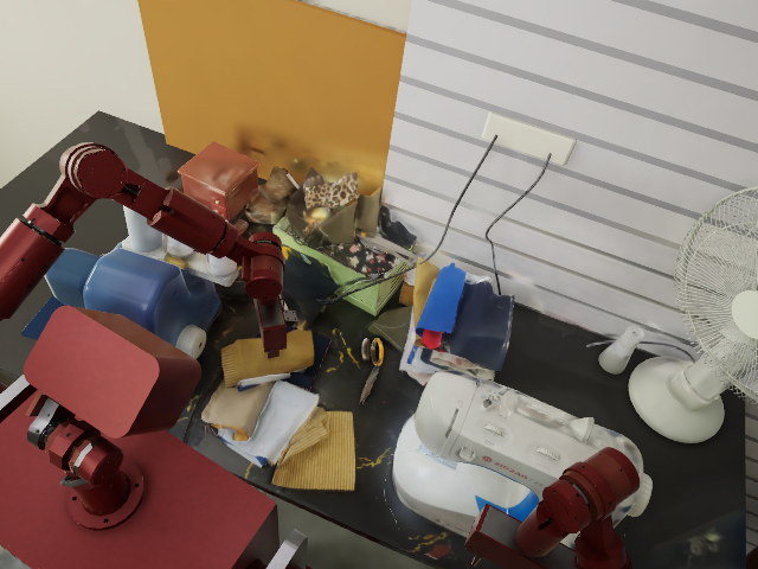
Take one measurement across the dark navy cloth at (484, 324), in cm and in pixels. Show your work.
True size ≈ 11.6 cm
Opposite edges: (456, 315), (510, 333)
Size in the image = √((510 - 456)² + (333 - 315)²) = 57 px
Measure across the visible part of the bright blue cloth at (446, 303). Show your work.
True size ≈ 6.7 cm
Opposite edges: (428, 296), (457, 308)
Size in the image = √((457 - 428)² + (308 - 296)²) = 31 px
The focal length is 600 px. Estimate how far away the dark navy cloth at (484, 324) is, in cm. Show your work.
Depth = focal length · true size / size in the image = 600 · 11.6 / 57 = 122.1 cm
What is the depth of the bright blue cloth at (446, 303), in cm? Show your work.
Depth = focal length · true size / size in the image = 600 · 6.7 / 31 = 129.7 cm
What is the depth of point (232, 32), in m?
1.36
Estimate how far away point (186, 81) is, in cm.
151.3
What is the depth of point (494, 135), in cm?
115.8
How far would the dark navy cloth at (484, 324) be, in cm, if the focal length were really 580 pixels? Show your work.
Depth = focal length · true size / size in the image = 580 · 11.6 / 57 = 118.0 cm
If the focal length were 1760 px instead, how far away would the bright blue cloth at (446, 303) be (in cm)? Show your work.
Depth = focal length · true size / size in the image = 1760 · 6.7 / 31 = 380.4 cm
